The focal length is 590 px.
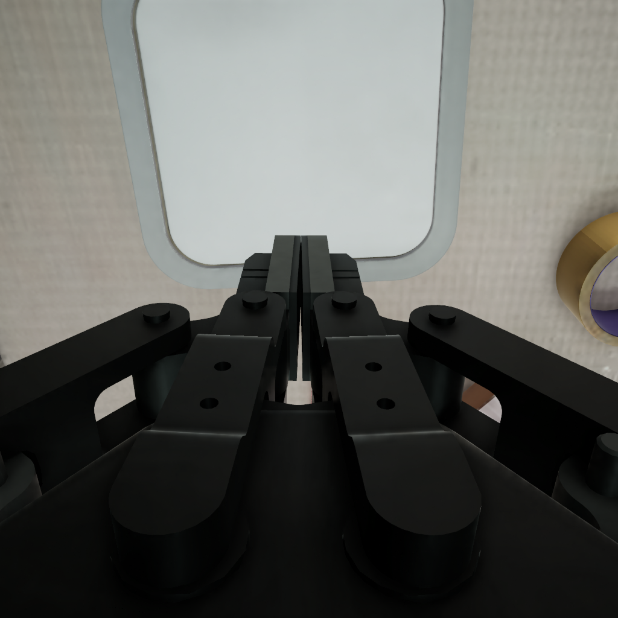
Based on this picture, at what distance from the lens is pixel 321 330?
10.7 centimetres

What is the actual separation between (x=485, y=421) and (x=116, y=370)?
0.227ft

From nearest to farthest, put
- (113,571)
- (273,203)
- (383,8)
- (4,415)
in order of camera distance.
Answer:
(113,571) → (4,415) → (383,8) → (273,203)

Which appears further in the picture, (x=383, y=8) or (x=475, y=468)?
(x=383, y=8)

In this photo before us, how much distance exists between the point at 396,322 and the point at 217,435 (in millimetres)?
59

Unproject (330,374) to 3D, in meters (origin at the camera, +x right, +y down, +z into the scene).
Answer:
(0.003, 0.010, 0.090)

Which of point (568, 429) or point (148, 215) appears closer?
point (568, 429)

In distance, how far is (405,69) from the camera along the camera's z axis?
0.767 feet

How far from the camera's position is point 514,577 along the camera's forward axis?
0.062 meters

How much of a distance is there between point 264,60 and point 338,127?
3.9 centimetres

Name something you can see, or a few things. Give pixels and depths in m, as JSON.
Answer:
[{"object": "tan tape roll", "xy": [582, 259], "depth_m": 0.422}]

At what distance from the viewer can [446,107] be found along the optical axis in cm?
24.0

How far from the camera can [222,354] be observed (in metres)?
0.090

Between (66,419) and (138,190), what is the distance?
178 millimetres

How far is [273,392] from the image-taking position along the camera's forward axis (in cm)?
10.0

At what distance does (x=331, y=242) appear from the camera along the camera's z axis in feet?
0.876

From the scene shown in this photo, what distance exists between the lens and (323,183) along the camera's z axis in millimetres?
255

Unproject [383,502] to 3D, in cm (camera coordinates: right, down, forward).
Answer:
(0.8, 2.0, 6.0)
